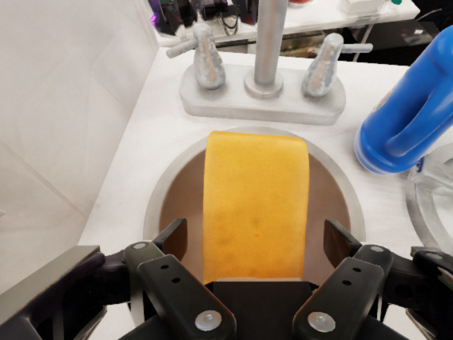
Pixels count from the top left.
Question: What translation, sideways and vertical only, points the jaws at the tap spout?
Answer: Right 11 millimeters, up 129 millimeters.

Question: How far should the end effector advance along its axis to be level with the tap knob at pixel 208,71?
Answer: About 45 millimeters.

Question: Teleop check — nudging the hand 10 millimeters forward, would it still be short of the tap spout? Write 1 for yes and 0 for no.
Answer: 1

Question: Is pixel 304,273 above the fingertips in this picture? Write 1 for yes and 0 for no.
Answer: 0.

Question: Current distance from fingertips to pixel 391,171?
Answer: About 108 millimeters.

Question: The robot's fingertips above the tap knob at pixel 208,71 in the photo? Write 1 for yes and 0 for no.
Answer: 0.

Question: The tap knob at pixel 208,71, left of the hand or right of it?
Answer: Left.

